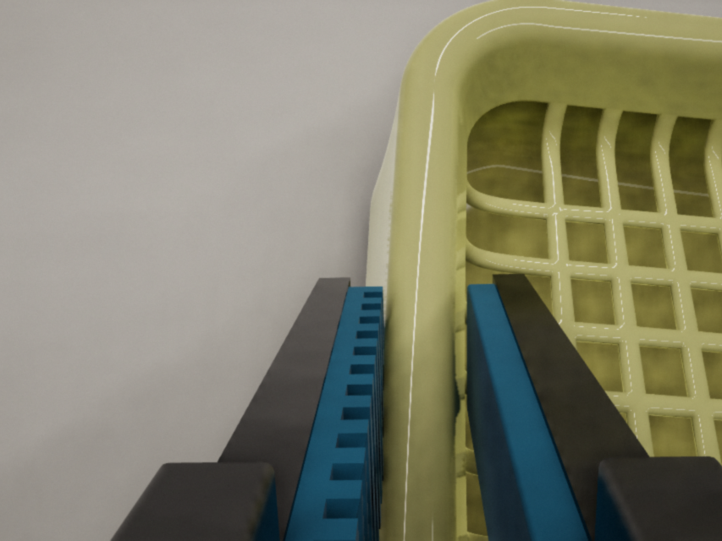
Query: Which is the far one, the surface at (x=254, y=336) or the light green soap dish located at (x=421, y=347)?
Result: the surface at (x=254, y=336)
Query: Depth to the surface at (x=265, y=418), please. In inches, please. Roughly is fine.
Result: approximately 2 inches
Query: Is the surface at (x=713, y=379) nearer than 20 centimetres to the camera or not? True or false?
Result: true
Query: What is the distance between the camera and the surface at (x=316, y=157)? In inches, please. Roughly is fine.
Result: approximately 5 inches
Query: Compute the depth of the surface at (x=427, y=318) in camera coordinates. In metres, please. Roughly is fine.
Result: approximately 0.08 metres
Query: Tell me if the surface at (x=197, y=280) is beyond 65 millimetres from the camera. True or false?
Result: true
